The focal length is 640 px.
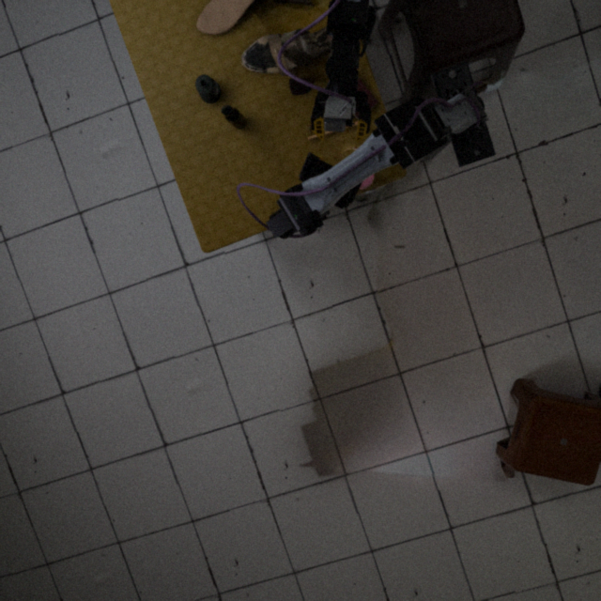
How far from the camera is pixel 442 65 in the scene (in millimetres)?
1695

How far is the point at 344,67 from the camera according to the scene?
1.17 metres

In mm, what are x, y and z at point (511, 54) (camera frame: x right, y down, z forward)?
(590, -688, 1793)

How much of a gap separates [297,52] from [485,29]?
2.015 feet

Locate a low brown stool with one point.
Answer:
(578, 428)

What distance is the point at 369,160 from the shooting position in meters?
1.04

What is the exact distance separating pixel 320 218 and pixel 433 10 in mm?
855

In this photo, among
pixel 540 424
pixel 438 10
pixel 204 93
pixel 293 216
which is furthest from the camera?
pixel 540 424

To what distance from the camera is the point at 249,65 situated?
1.44 metres

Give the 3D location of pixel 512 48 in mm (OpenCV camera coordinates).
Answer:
(574, -683, 1735)

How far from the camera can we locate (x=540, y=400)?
204.2 centimetres

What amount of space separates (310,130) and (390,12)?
70.4 centimetres

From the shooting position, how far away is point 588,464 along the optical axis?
2.05 metres

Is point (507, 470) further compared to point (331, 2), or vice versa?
point (507, 470)

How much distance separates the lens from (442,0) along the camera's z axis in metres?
1.68

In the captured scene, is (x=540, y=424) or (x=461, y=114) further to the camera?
(x=540, y=424)

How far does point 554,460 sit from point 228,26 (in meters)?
1.62

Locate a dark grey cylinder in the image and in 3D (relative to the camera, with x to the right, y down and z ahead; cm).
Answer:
[212,96], at (-19.4, -45.1, 141.5)

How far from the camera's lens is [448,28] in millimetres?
1684
